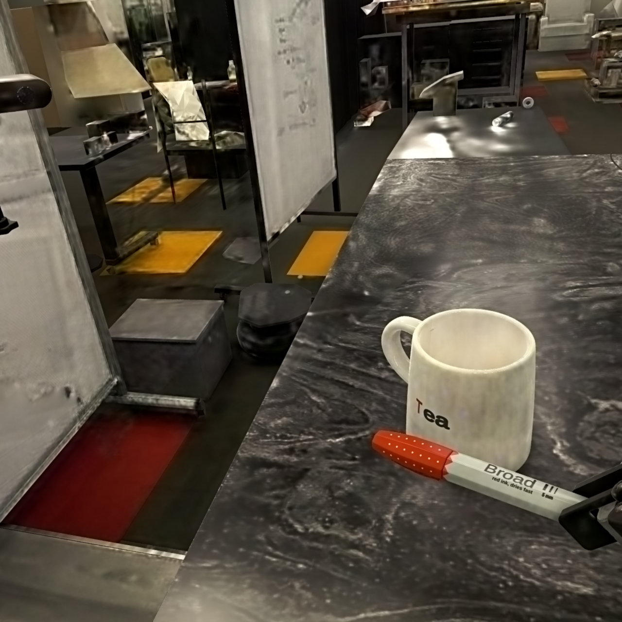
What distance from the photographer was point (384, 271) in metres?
0.768

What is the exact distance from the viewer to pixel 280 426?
1.694ft

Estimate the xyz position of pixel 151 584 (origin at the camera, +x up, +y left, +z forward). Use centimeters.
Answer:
(-71.3, 41.6, 148.5)

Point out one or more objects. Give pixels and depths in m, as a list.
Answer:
- marker [550,507]: 0.296 m
- white mug [463,394]: 0.398 m

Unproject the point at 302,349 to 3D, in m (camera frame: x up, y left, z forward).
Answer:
(-0.042, 0.010, 0.622)

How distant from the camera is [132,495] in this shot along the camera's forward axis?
5.764 ft

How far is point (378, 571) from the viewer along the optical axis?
0.382 meters

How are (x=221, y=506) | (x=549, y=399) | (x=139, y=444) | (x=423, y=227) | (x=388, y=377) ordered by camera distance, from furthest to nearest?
(x=139, y=444)
(x=423, y=227)
(x=388, y=377)
(x=549, y=399)
(x=221, y=506)

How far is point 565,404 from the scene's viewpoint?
50.7cm

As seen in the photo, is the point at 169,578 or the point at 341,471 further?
the point at 169,578

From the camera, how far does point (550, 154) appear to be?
1172 millimetres

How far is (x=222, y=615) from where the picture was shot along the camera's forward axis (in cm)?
36.5

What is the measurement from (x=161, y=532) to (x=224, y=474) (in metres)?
0.261

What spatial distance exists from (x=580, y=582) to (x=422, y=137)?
1198 millimetres

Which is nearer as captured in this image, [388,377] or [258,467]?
[258,467]

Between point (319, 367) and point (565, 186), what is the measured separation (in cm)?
65.4

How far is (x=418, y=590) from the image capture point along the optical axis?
367mm

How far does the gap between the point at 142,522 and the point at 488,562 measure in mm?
1493
